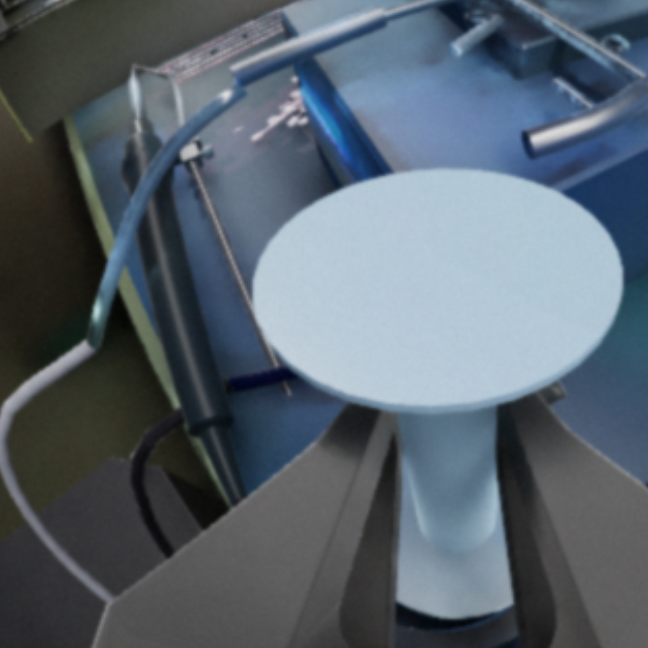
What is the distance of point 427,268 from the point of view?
0.079m

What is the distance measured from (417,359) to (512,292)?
17mm

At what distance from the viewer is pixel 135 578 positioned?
2.152 ft

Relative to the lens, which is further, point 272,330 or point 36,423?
point 36,423

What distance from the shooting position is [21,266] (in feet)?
4.338

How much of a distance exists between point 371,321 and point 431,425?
3.0 cm

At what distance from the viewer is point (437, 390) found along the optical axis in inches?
2.46

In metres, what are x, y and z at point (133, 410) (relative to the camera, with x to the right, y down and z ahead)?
(-0.382, 0.181, 1.061)

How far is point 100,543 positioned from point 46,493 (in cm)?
41.5

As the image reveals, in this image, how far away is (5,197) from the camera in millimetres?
1482

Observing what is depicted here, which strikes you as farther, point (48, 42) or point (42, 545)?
point (42, 545)

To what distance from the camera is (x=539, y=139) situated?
0.103 meters

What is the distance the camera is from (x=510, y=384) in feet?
0.200

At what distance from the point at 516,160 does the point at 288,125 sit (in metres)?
0.151

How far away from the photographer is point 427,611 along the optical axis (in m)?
0.122

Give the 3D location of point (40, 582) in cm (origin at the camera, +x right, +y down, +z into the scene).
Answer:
(-41.5, 37.6, 67.1)

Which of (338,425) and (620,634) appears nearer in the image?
(620,634)
